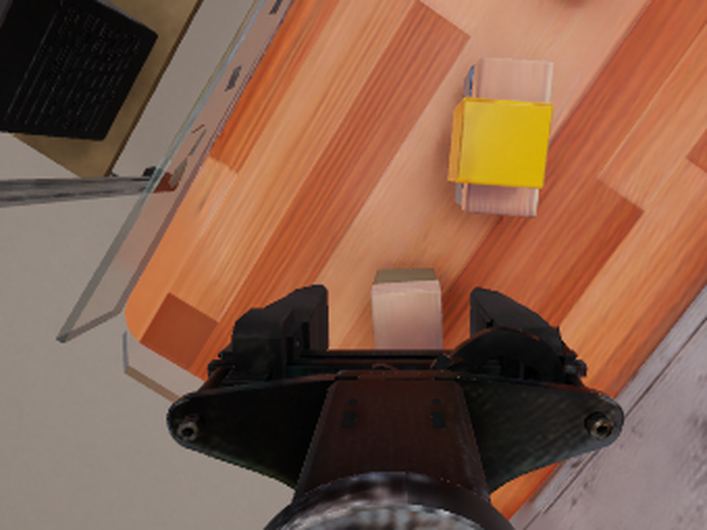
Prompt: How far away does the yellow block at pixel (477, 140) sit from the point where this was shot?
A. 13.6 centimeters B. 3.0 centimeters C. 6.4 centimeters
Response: A

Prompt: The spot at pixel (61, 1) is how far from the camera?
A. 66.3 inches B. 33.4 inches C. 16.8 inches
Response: C

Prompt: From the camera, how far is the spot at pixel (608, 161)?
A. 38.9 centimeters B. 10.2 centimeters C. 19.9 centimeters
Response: C

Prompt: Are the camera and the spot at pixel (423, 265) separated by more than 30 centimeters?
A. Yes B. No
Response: B

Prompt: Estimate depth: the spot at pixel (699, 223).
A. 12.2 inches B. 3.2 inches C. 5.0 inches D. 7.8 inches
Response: D

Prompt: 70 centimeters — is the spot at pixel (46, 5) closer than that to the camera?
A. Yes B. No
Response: A

